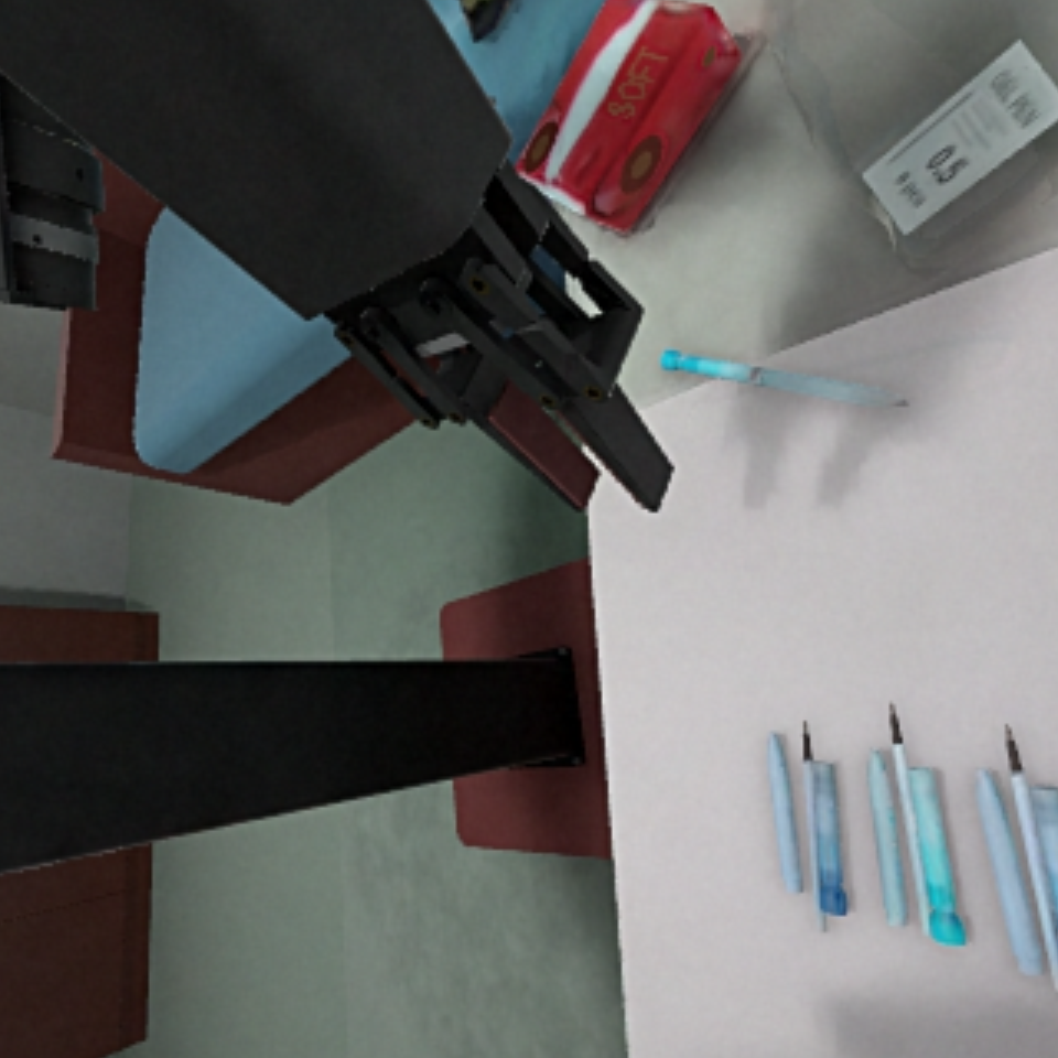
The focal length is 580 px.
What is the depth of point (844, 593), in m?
0.319
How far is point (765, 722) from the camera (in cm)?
34.1
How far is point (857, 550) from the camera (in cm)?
31.7
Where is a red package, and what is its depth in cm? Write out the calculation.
Location: (649, 117)
Edges: (569, 67), (690, 136)
Size in pixels = √((690 - 569)² + (136 - 67)²) = 139 px
Actual size ≈ 9.7 cm
Depth = focal length · actual size / size in pixels = 580 · 9.7 / 139 = 40.5 cm
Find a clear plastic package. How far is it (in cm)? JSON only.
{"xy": [861, 4], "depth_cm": 31.1}
